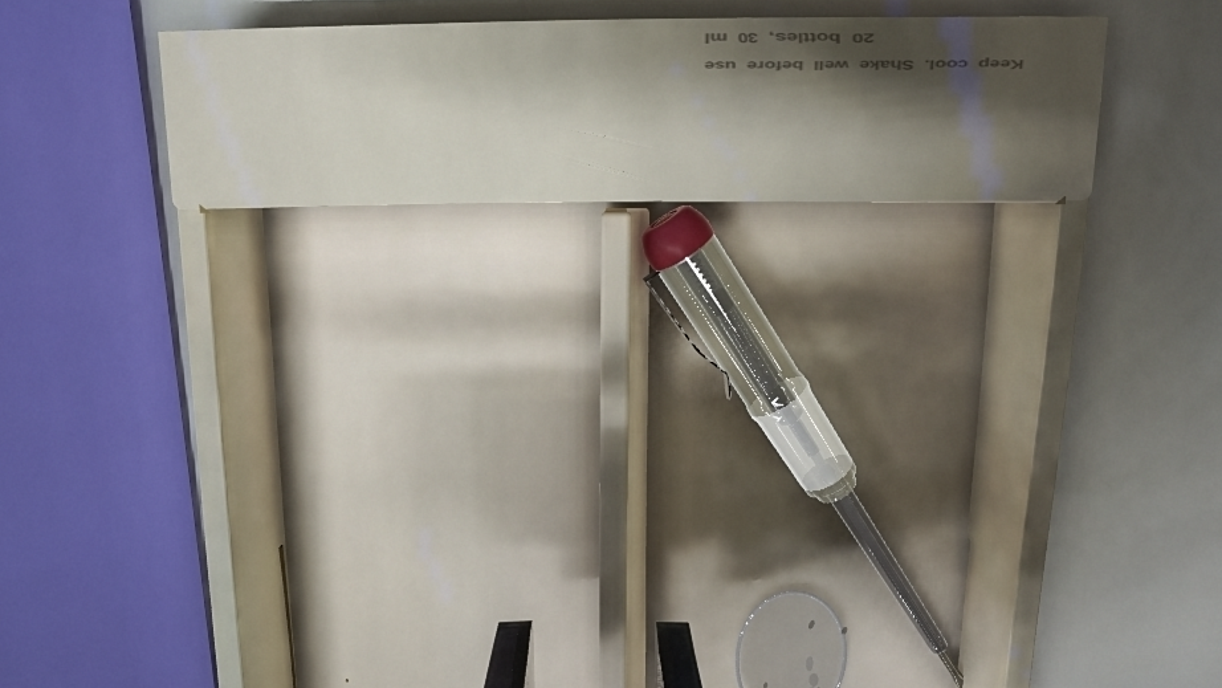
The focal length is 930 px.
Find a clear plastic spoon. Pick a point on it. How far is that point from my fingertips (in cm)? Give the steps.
Where the fingertips would meet: pixel (593, 661), depth ≈ 19.5 cm
Clear plastic spoon: pixel (785, 662), depth ≈ 23.1 cm
Ahead = object depth - fingertip depth = 23.1 - 19.5 = 3.6 cm
Right of the fingertips ≈ 4.8 cm
Down from the fingertips ≈ 1.2 cm
Straight-line distance = sqrt(ahead^2 + right^2 + down^2) = sqrt(3.6^2 + 4.8^2 + 1.2^2) = 6.1 cm
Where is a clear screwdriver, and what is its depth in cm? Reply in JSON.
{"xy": [744, 330], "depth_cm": 20.0}
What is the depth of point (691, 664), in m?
0.17
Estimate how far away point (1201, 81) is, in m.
0.21
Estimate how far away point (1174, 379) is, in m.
0.22
